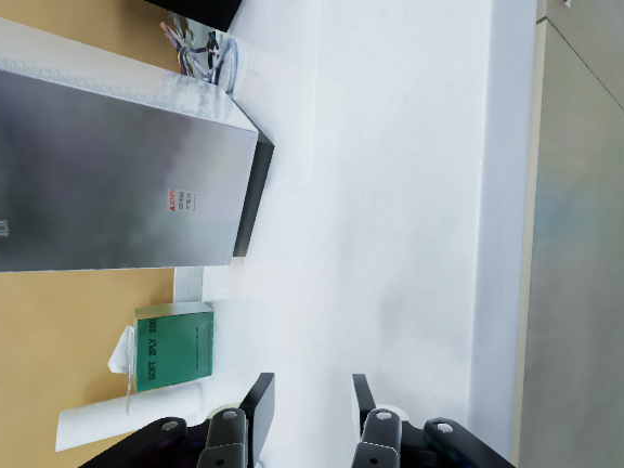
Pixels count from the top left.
What depth would a depth sensor at the camera report for the green tissue box at x=168, y=338, in centimeters?
Answer: 49.8 cm
I'd like the distance from the camera to the surface at x=248, y=185. I need it in centimeters.
Answer: 33.7 cm
Of the two, the surface at x=432, y=87 and the surface at x=550, y=196, which one is farther back?
Answer: the surface at x=550, y=196
Is the surface at x=592, y=250 more remote from the camera than the surface at x=525, y=426?
Answer: yes
Relative to the surface at x=393, y=49, how far back does the surface at x=239, y=124 sit, in centimeters?
Answer: 13.1 cm
